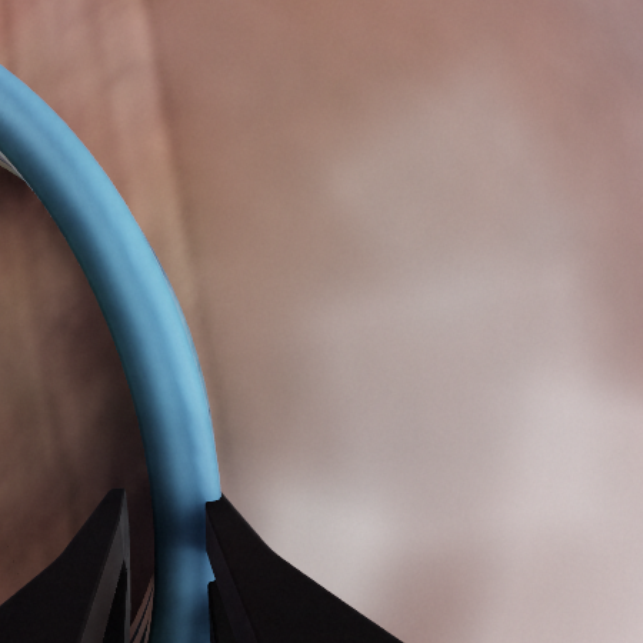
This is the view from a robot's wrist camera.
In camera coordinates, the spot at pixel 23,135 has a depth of 3.7 in.
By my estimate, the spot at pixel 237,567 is 2.8 in from the camera.
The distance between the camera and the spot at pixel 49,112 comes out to 3.8 in.
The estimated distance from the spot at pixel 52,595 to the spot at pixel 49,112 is 3.4 in.
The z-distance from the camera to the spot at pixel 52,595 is 2.3 in.
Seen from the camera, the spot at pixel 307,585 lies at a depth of 2.7 in.
